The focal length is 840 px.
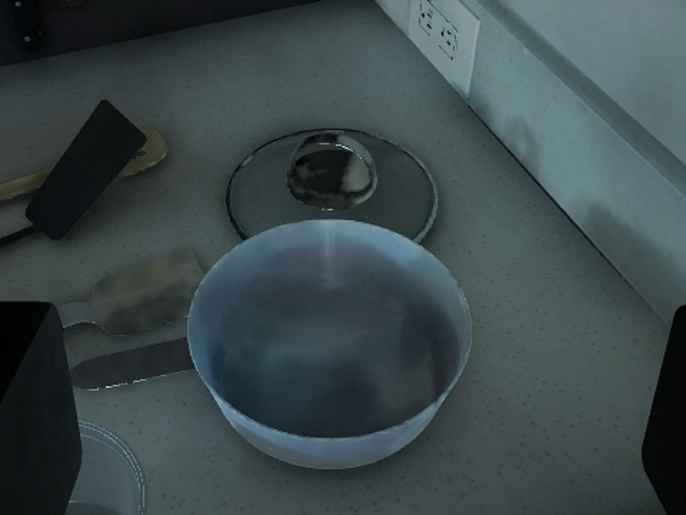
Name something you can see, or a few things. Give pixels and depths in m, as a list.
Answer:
- bowl (385, 319): 0.608 m
- black-handled utensil (102, 378): 0.569 m
- scraper (145, 302): 0.616 m
- black spatula (85, 172): 0.673 m

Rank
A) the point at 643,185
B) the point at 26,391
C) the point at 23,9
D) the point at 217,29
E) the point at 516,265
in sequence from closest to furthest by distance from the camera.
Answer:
the point at 26,391 → the point at 643,185 → the point at 516,265 → the point at 23,9 → the point at 217,29

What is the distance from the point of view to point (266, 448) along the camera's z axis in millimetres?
504

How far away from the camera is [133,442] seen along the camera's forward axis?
21.19 inches

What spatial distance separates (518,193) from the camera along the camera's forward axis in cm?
70.9

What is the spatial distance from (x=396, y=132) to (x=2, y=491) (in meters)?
0.713

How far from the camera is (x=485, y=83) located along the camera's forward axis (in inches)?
29.68

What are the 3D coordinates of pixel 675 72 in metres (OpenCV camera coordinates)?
(0.221, -0.123, 0.565)

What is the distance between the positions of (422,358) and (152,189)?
0.279 meters

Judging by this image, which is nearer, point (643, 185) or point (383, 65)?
point (643, 185)

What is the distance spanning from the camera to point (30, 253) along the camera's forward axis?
2.140 ft

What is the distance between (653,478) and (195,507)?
0.454 m

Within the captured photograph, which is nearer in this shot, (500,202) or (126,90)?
(500,202)

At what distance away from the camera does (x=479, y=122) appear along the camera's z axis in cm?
77.6

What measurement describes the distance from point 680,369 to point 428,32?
77.0cm

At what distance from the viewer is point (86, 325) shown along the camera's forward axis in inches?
23.78

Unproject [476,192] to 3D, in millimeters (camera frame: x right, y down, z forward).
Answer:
(112, -55, 710)

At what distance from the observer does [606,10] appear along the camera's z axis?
0.610 metres
